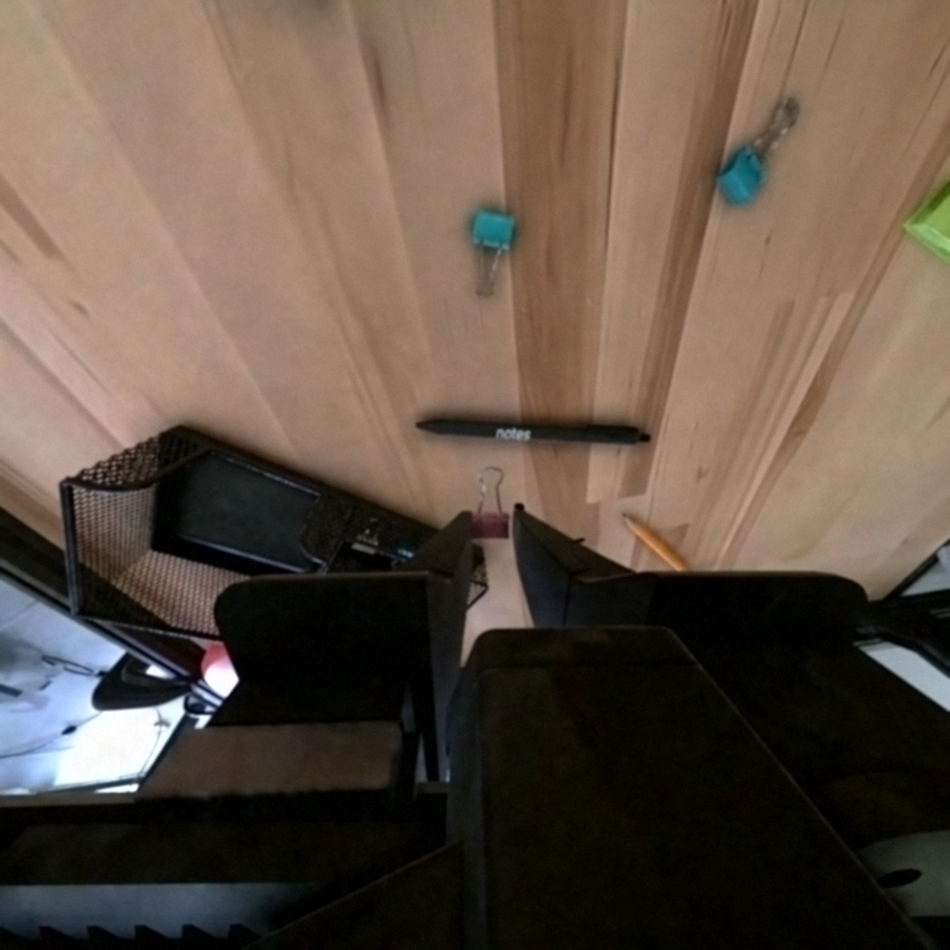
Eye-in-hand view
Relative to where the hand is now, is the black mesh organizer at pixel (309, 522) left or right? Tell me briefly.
Hmm, left.

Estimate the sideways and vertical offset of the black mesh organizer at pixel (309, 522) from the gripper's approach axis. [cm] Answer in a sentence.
The gripper should go 9.3 cm to the left and 2.0 cm down.

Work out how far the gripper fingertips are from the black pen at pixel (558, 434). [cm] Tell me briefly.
That's about 7.7 cm.

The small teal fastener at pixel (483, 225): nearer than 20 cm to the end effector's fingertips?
yes

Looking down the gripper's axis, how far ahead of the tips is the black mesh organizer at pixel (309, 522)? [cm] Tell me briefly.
Estimated 3.5 cm.

